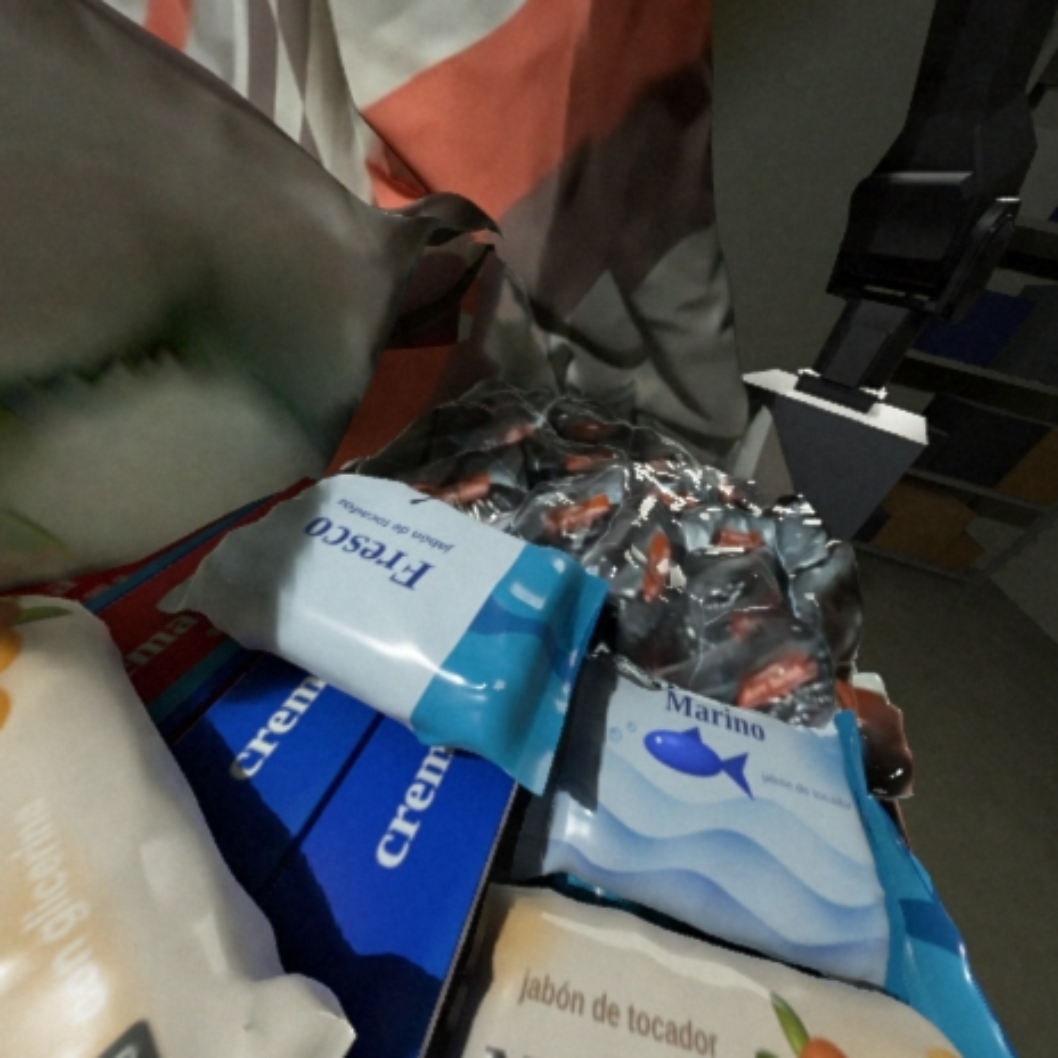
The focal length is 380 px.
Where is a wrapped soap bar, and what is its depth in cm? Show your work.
Position in the image: (345, 578)
Opposite edges: (227, 533), (574, 683)
Span in pixels = √((574 − 227)² + (683 − 533)²) = 378 px
True span ≈ 9.4 cm
Depth = focal length × true span ÷ span in pixels = 380 × 9.4 ÷ 378 = 9.4 cm
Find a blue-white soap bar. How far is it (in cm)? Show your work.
Position in the image: (714, 833)
Opposite edges: (709, 933), (777, 720)
Span in pixels = √((777 − 709)² + (933 − 720)²) = 224 px
True span ≈ 6.4 cm
Depth = focal length × true span ÷ span in pixels = 380 × 6.4 ÷ 224 = 10.9 cm
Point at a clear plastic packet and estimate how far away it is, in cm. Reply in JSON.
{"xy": [580, 464], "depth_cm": 21.1}
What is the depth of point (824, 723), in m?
0.138
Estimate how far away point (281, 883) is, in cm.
6.9
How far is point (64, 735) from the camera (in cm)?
6.1
